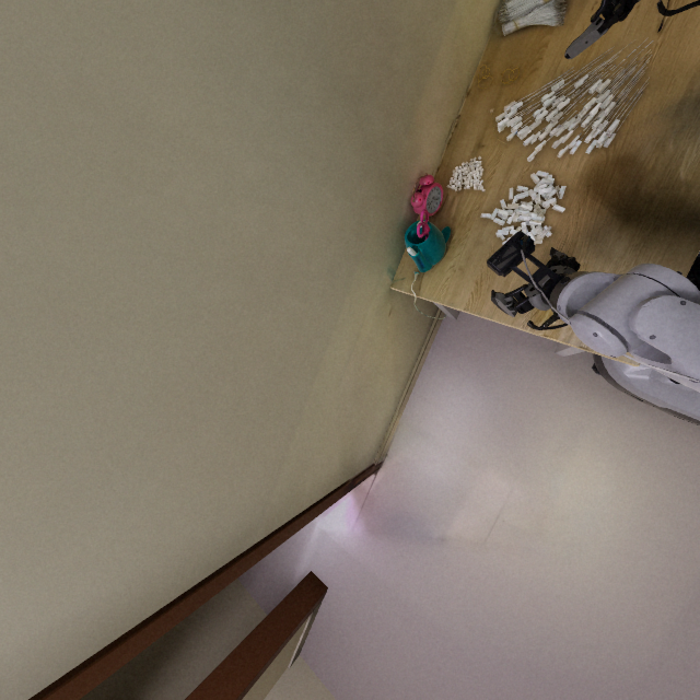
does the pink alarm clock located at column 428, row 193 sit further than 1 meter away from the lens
no
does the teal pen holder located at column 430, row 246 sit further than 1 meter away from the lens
no
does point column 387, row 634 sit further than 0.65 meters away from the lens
yes
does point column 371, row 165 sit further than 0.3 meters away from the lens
yes
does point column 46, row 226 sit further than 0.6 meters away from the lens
no
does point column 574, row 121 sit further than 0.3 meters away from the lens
yes
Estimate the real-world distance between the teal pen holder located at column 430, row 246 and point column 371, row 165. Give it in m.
0.244 meters
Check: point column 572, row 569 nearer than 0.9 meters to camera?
no
